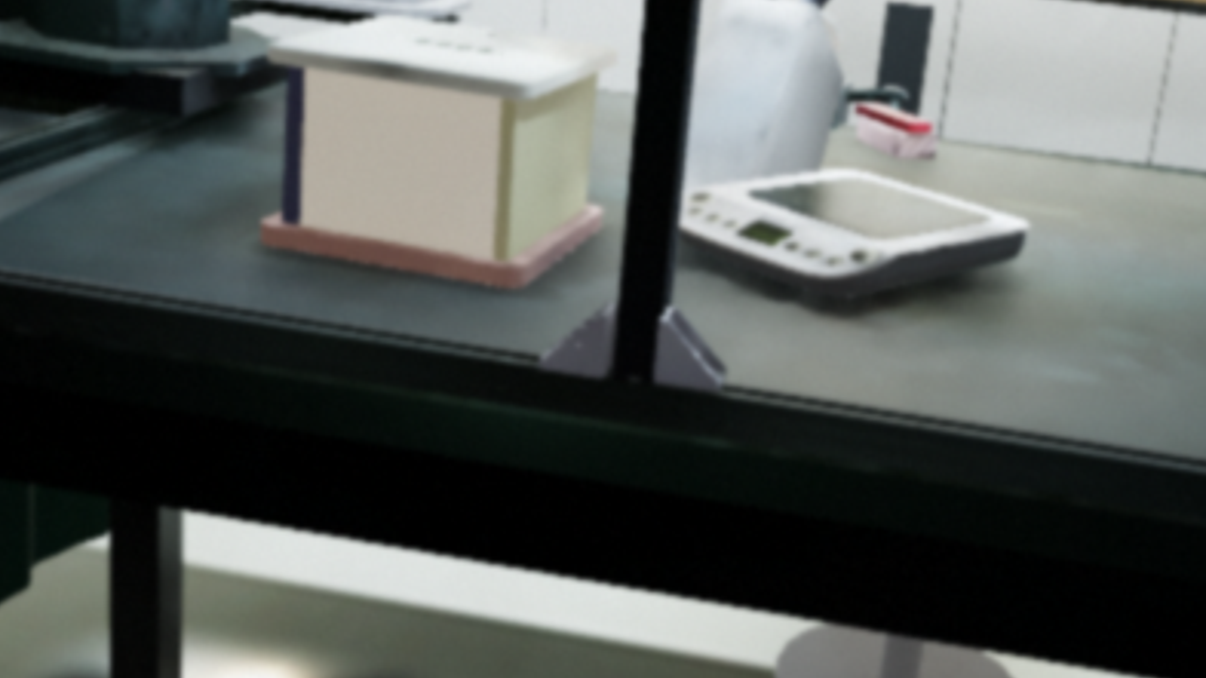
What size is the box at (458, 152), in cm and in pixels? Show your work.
Real size ≈ 17.7 cm
Opposite edges: (286, 128), (589, 171)
Size in the image = √((589 - 286)² + (171 - 128)²) = 306 px
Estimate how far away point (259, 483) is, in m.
0.761
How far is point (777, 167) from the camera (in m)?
1.111
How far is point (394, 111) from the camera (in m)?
0.855
